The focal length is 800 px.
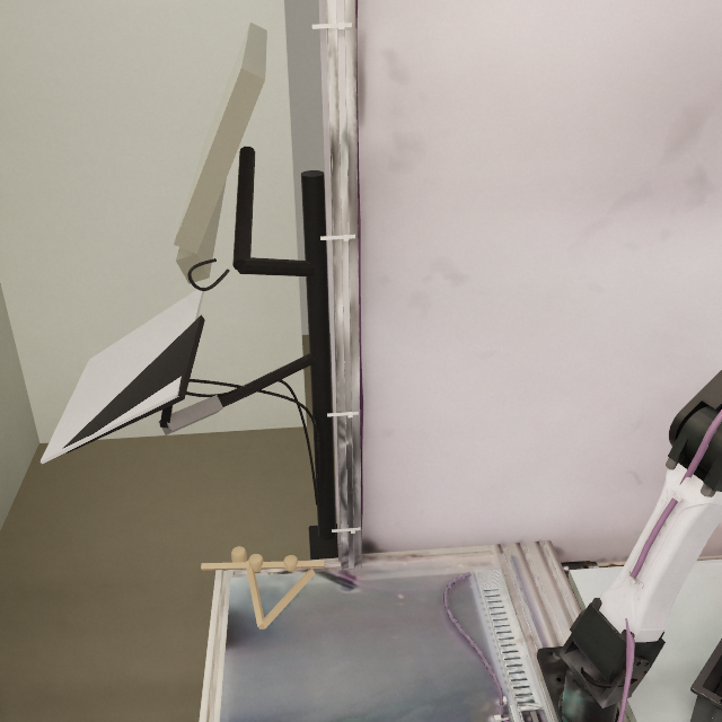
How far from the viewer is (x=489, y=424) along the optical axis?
112.2 cm

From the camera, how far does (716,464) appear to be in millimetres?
800

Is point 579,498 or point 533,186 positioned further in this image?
point 579,498

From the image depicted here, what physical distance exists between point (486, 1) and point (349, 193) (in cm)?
25.0

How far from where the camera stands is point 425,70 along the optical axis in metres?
0.888

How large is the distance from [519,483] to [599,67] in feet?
1.899

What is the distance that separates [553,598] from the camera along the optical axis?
112.9 centimetres

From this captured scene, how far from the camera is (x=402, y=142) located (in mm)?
924

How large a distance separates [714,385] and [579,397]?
28.0cm

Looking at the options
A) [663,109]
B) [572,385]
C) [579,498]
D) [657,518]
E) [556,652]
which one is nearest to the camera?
[657,518]

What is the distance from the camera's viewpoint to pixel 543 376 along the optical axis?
1090 millimetres

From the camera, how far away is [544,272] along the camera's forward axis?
40.01 inches

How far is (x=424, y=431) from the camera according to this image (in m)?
1.119

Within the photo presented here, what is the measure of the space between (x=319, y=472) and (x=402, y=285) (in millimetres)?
352

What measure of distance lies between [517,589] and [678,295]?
0.469 meters

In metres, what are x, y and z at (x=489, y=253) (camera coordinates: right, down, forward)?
(0.159, -0.134, 0.998)

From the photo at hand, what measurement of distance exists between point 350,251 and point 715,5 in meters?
0.482

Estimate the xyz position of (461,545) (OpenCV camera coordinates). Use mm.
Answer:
(154, 281, 1224)

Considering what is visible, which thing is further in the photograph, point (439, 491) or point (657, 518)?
point (439, 491)

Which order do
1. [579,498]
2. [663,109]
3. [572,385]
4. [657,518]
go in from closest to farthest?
1. [657,518]
2. [663,109]
3. [572,385]
4. [579,498]

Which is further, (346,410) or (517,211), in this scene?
(346,410)

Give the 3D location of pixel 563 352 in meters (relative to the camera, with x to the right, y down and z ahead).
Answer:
(0.271, -0.011, 1.075)

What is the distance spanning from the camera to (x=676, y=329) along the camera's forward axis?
1.072 meters
